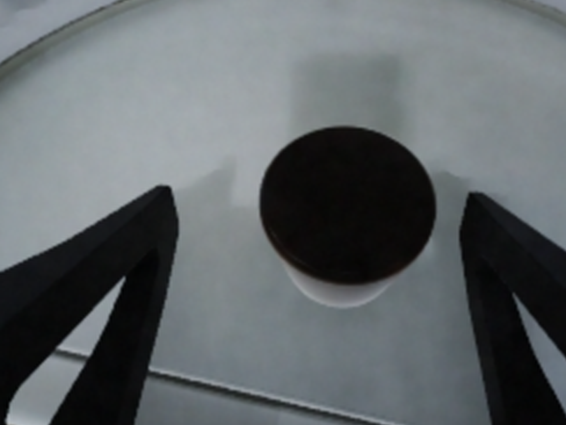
Input: Range to the surface at [363, 179]?
A: 9.9 centimeters B: 4.6 centimeters C: 2.1 centimeters
Output: A: 9.9 centimeters
Input: What depth does the camera see the surface at [532, 356] at?
A: 2.3 centimeters B: 4.7 centimeters C: 9.6 centimeters D: 19.5 centimeters
Output: C: 9.6 centimeters
Input: Need depth of the surface at [367, 268] from the camera.
A: 9.2 centimeters B: 2.0 centimeters C: 4.3 centimeters D: 19.6 centimeters
Output: A: 9.2 centimeters
Input: What's the z-distance of the surface at [520, 293] from the camera?
A: 16.8 centimeters B: 4.1 centimeters C: 34.0 centimeters D: 8.3 centimeters
Output: D: 8.3 centimeters
Input: which is nearer, the surface at [550, 293] or the surface at [305, 235]
A: the surface at [550, 293] B: the surface at [305, 235]
Output: A: the surface at [550, 293]
Input: Give me the depth of the surface at [497, 354].
A: 15.0 centimeters B: 36.0 centimeters C: 23.3 centimeters D: 9.7 centimeters
Output: D: 9.7 centimeters
Input: How much distance lies between the surface at [520, 293] and the surface at [550, 293], point to point? Measure in centimeters.
Output: 1.1 centimeters.
